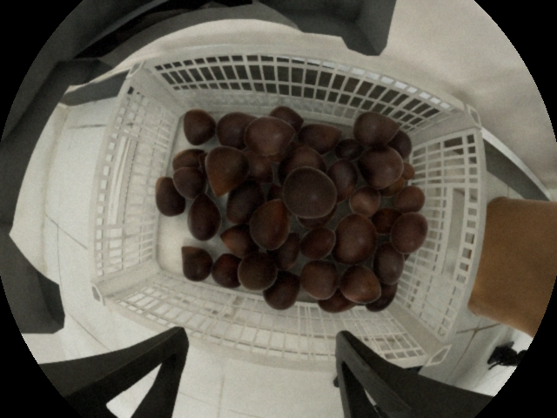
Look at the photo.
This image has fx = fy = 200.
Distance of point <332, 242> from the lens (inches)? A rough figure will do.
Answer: Approximately 8 inches
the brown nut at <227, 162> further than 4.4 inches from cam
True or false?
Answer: True
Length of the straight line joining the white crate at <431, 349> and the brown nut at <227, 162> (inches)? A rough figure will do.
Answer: Approximately 12 inches
